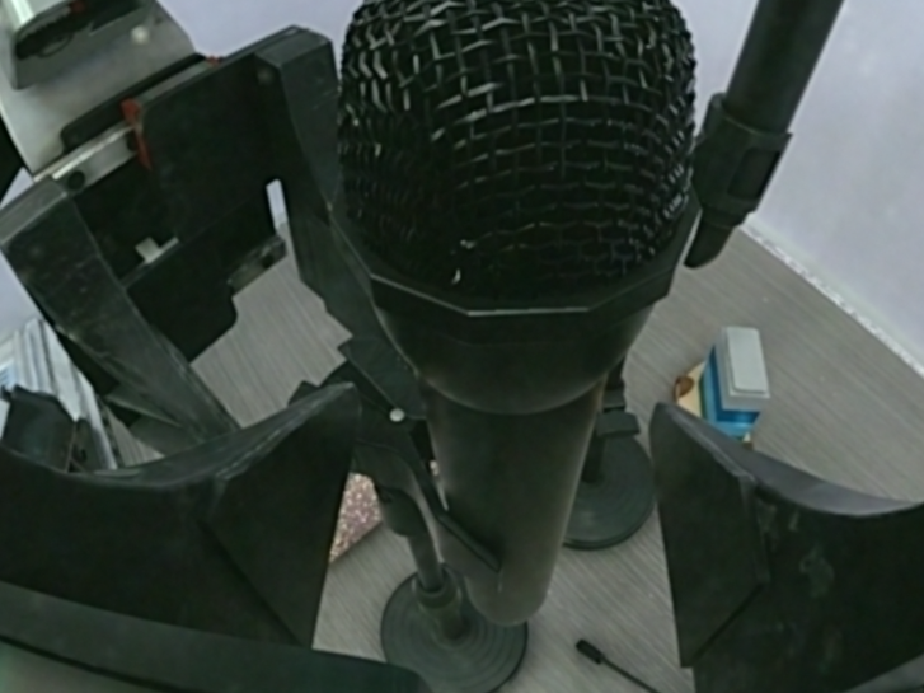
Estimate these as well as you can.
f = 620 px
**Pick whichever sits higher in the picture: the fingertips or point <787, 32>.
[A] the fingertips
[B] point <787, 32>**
B

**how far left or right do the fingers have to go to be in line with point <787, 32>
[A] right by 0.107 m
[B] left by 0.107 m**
A

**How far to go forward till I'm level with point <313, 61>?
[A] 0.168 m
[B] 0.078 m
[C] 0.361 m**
B

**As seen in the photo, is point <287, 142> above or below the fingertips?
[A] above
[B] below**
A

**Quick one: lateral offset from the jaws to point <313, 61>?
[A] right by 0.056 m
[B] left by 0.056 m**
B

